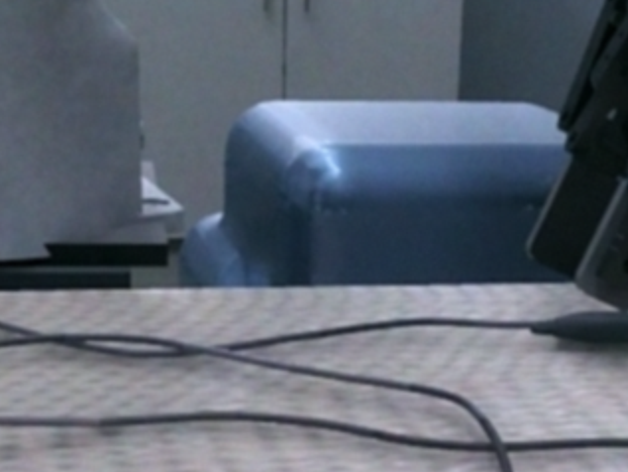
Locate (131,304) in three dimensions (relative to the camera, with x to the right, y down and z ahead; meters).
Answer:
(-0.066, 0.025, 0.584)

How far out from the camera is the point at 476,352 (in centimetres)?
53.3

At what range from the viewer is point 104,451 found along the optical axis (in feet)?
1.407

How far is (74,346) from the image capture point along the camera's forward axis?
1.695ft

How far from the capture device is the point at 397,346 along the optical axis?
1.765ft

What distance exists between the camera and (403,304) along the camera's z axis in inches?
23.41

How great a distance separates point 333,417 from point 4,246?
222 millimetres

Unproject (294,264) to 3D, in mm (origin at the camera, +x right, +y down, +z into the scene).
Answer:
(-10, 14, 777)

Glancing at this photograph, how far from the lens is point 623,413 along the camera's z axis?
1.546ft

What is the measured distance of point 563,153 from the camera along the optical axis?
0.798 meters

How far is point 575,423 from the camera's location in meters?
0.461

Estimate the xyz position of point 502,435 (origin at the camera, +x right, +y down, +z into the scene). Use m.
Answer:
(0.053, 0.056, 0.449)

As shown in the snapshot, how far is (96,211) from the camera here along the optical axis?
0.666m
